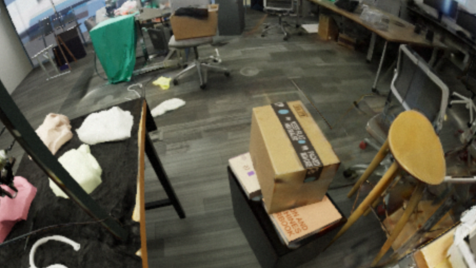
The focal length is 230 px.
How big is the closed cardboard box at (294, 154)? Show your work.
Real size ≈ 40.1 cm
Edges: (279, 102), (308, 204)
Size in the image = √((308 - 279)² + (204 - 102)²) = 106 px
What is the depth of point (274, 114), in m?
0.826
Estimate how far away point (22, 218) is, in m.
0.551
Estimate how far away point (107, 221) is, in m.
0.421
